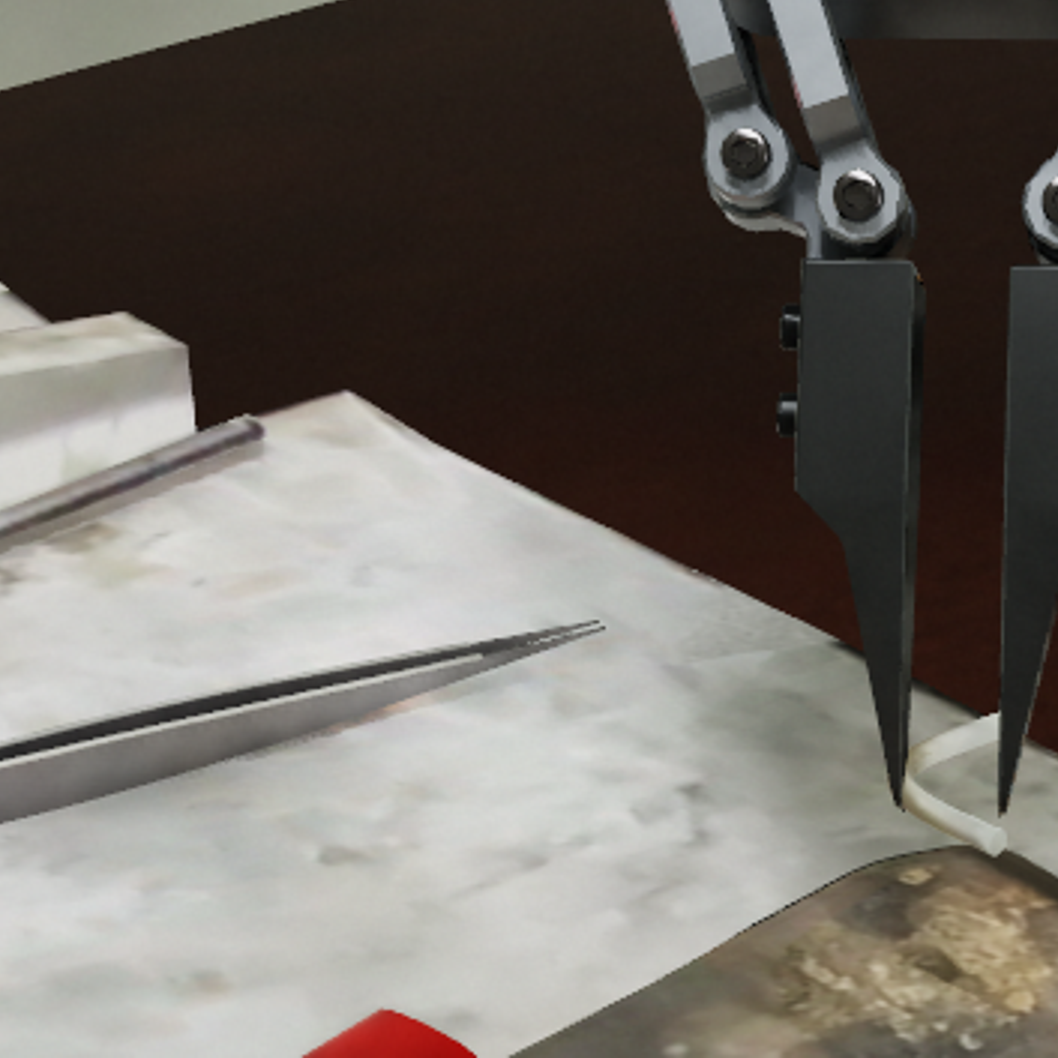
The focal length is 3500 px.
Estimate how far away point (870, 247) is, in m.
0.387
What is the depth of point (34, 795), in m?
0.505
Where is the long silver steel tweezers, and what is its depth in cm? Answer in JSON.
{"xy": [211, 720], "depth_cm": 51.3}
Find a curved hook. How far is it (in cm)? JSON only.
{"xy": [918, 762], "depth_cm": 39.4}
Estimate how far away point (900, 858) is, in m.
0.431
